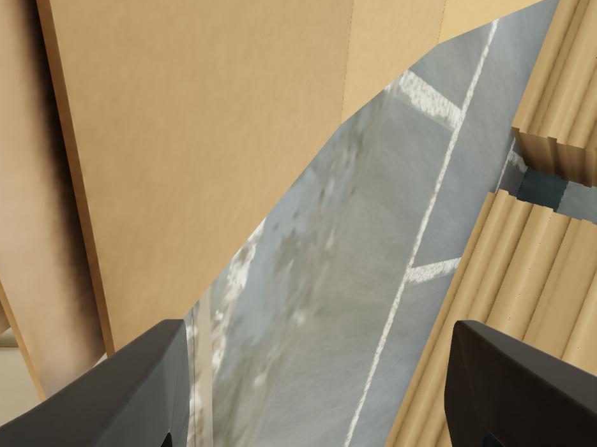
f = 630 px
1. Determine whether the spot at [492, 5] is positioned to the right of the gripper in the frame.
yes
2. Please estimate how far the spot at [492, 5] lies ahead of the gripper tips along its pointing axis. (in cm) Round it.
17 cm
